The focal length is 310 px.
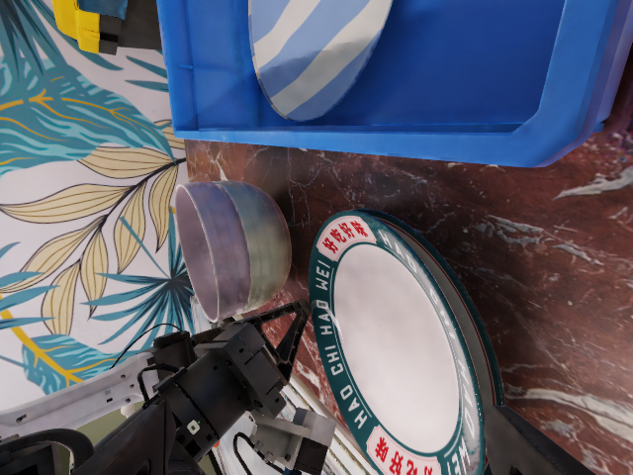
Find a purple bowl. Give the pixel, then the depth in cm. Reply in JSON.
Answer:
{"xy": [225, 250], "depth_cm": 28.3}

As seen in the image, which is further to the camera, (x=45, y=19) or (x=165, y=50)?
(x=45, y=19)

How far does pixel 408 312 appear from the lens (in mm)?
202

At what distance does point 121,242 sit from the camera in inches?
28.41

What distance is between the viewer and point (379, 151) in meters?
0.109

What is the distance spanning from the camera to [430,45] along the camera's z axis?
0.188 meters

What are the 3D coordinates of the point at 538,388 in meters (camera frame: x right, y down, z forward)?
(0.124, 0.084, 0.174)

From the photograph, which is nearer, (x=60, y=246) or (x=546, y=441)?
(x=546, y=441)

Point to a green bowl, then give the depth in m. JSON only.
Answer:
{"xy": [273, 227], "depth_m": 0.317}

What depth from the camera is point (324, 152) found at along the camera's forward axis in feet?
0.956

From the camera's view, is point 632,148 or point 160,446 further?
point 632,148

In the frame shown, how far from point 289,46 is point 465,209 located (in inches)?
8.48

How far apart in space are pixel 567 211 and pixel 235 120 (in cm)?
32.7

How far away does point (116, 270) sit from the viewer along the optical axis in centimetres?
73.0

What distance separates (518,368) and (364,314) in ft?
0.361

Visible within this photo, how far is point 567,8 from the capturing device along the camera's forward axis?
6.3cm

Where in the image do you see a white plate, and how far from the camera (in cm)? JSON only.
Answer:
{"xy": [406, 333], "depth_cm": 20.8}

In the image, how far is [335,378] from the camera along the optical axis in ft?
0.980

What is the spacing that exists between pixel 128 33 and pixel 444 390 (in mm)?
659

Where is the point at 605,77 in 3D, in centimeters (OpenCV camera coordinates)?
(6.0, -3.3, 6.5)
